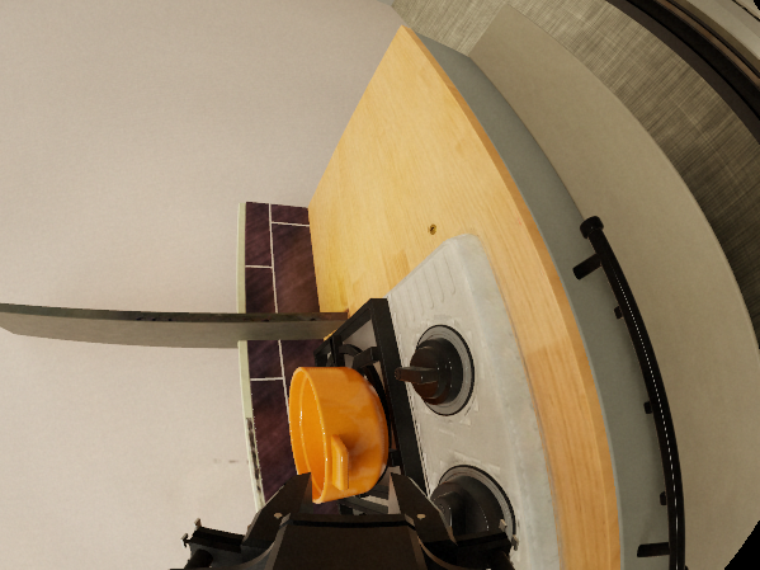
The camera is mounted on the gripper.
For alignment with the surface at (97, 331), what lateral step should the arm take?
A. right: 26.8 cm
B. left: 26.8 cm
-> B
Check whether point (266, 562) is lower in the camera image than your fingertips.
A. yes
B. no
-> A
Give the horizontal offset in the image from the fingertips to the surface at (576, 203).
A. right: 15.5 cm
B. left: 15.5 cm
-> A
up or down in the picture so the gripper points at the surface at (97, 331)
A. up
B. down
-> A
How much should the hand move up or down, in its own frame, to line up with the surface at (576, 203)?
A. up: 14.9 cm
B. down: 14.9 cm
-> A
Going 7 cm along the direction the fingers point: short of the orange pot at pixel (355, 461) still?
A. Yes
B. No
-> B
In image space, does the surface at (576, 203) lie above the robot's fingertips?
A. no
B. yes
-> B
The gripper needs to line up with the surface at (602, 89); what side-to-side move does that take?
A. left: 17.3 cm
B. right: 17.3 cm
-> B
